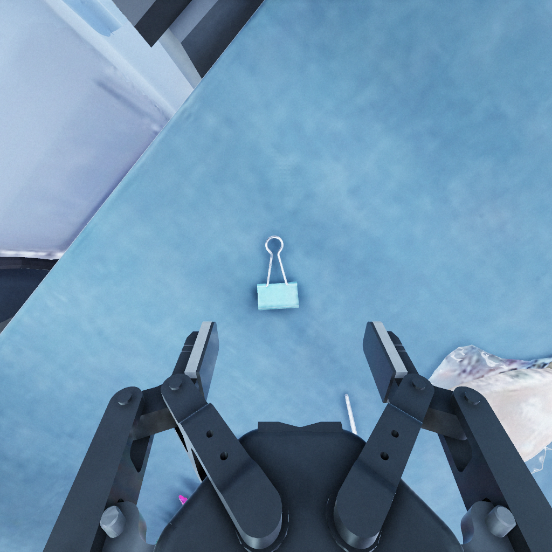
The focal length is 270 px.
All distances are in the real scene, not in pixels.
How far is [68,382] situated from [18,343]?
0.050 metres

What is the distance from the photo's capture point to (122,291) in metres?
0.209

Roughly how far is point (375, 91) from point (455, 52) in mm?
53

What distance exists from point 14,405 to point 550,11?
0.486m

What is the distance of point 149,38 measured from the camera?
157 millimetres

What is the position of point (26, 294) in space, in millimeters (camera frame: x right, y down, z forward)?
(-346, 25, 376)

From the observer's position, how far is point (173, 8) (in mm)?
153

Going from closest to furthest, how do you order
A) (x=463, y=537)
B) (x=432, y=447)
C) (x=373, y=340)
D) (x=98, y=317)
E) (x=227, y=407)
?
1. (x=463, y=537)
2. (x=373, y=340)
3. (x=98, y=317)
4. (x=227, y=407)
5. (x=432, y=447)

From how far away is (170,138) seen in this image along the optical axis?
178 mm

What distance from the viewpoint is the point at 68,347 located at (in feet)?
0.730

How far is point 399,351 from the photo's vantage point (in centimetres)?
13.6

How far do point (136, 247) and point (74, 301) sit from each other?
6.9cm

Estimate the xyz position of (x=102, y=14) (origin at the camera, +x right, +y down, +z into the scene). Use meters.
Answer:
(-0.318, -0.480, 0.497)

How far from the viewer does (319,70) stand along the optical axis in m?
0.169

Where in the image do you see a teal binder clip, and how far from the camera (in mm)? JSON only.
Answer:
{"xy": [281, 292], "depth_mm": 205}

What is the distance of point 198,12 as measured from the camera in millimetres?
160

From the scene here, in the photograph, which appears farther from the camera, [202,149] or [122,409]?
[202,149]

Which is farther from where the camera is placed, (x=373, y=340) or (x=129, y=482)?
(x=373, y=340)
